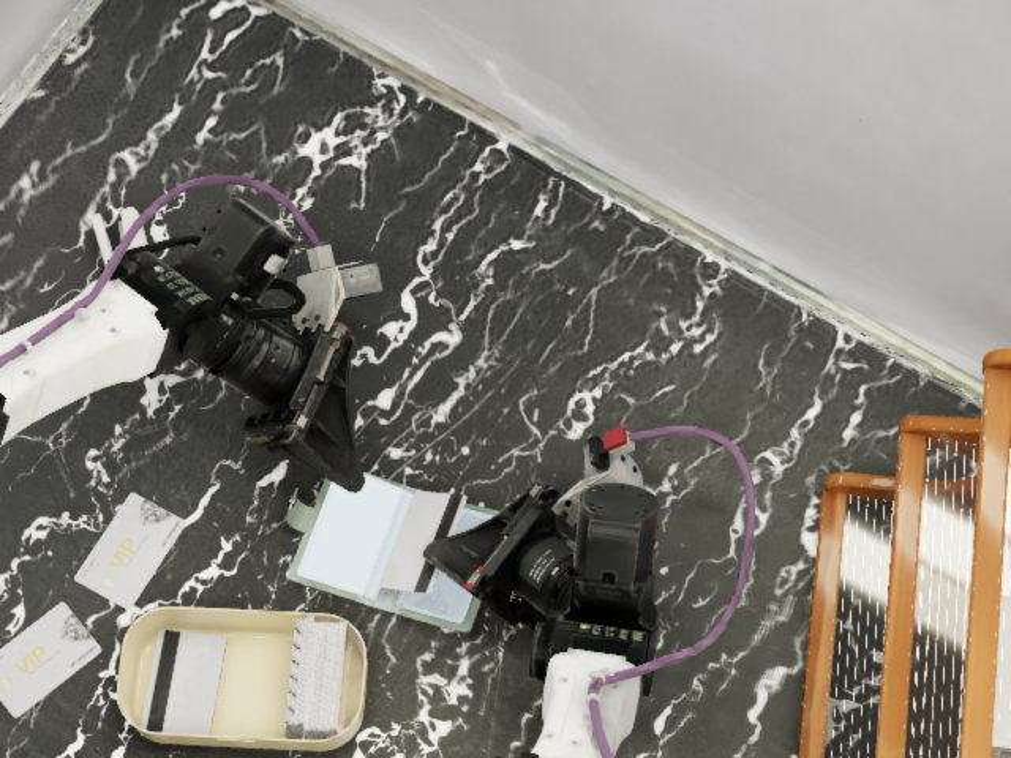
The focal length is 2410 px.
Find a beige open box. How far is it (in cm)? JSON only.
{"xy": [247, 656], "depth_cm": 189.7}
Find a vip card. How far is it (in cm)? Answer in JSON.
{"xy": [68, 638], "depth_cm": 190.8}
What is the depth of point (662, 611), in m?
1.904
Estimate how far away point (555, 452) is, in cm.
195.8
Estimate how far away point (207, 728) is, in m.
1.870
